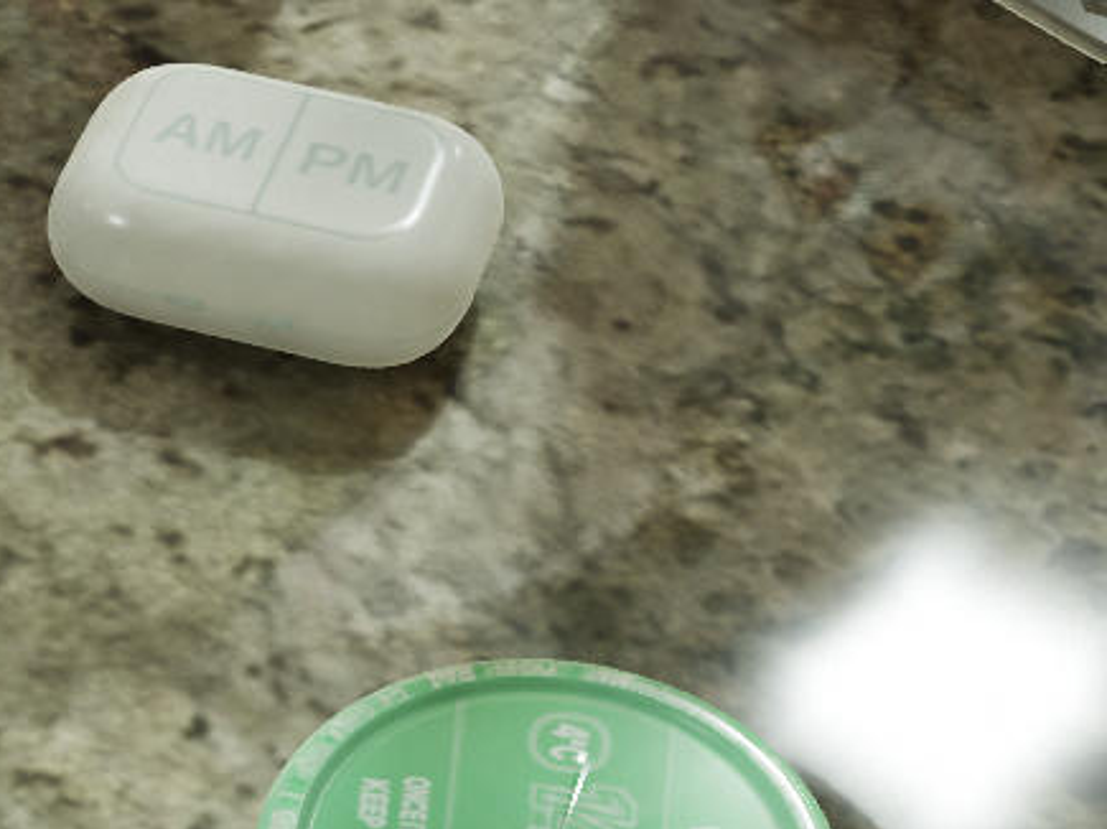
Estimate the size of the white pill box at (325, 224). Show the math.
Real size ≈ 5.9 cm
Edges: (66, 165), (488, 262)
Size in the image = √((488 − 66)² + (262 − 165)²) = 433 px
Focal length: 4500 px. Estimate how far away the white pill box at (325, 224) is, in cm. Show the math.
Distance = focal length × real size ÷ size in the image = 4500 × 5.9 ÷ 433 = 61.3 cm
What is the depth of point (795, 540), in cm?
59.9
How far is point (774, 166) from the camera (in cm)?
65.4
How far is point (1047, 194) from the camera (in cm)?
65.3
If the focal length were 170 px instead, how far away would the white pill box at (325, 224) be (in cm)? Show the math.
Distance = focal length × real size ÷ size in the image = 170 × 5.9 ÷ 433 = 2.3 cm
